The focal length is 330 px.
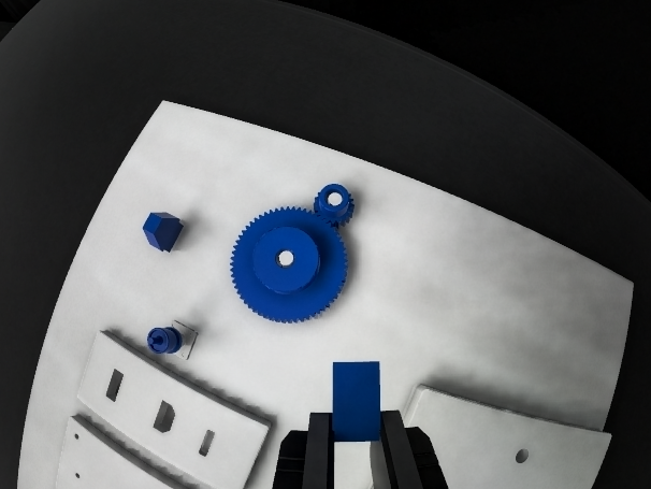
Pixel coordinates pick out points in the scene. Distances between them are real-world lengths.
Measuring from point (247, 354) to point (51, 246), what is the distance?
0.580ft

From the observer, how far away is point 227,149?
202mm

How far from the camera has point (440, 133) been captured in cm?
21.2

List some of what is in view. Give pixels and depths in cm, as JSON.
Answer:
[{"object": "small blue block", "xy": [164, 226], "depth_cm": 16.7}, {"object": "small blue cylinder", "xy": [168, 336], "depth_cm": 14.7}, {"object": "large blue disc", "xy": [274, 234], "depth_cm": 16.6}, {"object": "small blue gear", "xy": [334, 212], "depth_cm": 17.0}]

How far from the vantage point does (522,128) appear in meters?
0.21

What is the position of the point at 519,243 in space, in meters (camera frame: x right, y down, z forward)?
(0.121, 0.000, 0.184)

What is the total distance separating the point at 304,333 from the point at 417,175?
0.387 feet

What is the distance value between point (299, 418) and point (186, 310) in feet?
0.28

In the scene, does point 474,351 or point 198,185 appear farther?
point 198,185

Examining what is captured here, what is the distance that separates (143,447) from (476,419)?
0.624ft

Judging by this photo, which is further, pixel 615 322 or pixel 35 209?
pixel 35 209

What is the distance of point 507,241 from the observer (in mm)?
185

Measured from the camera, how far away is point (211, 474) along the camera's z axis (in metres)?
0.14

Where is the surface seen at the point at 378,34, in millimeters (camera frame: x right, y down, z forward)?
(44, -175, 239)

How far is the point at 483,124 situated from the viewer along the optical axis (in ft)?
0.70

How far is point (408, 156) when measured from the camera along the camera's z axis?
207mm

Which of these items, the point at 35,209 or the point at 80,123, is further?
the point at 80,123

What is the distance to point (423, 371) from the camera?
0.17 m
